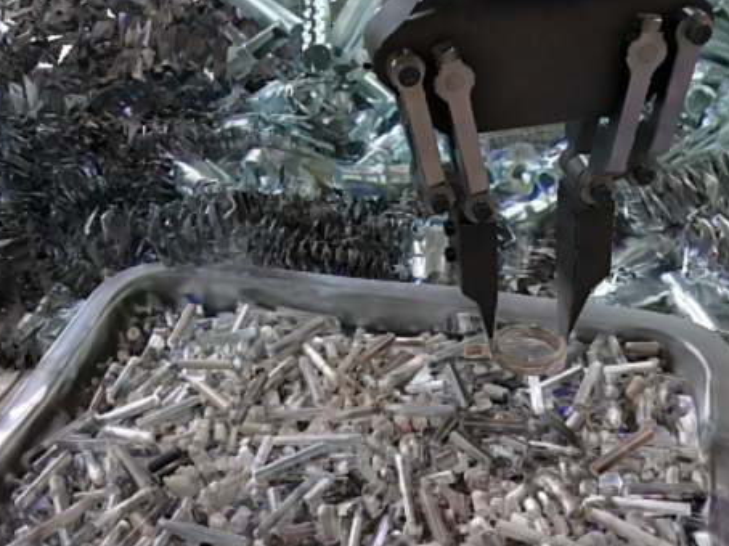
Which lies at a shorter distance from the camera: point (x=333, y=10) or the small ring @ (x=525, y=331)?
The small ring @ (x=525, y=331)

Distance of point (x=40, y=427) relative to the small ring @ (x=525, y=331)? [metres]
Around 0.18 m

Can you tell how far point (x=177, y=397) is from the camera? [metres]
Around 0.34 m

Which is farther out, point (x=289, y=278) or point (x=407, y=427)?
Point (x=289, y=278)

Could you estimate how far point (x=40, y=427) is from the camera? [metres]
Around 0.33 m

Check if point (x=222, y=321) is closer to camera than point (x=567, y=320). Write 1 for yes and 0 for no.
0

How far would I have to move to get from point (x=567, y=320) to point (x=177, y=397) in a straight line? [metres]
Around 0.14 m

